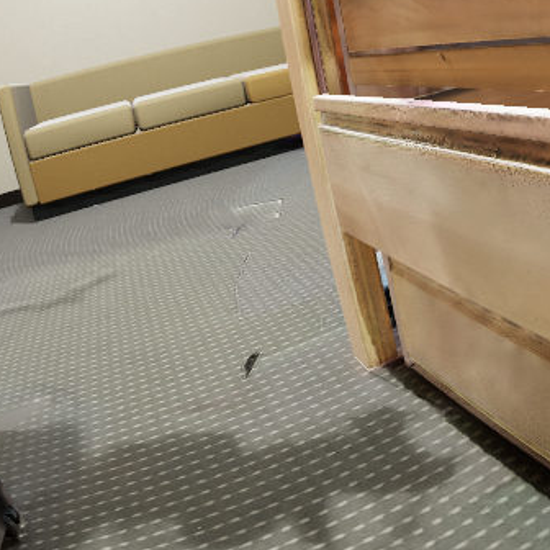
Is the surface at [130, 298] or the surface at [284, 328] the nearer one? surface at [284, 328]
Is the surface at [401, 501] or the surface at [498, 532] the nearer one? surface at [498, 532]
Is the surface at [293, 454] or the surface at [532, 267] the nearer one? surface at [532, 267]
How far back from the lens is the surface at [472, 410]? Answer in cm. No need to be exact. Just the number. 80
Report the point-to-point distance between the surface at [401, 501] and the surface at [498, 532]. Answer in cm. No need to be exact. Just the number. 14
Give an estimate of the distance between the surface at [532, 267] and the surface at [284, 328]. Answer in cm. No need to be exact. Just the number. 82
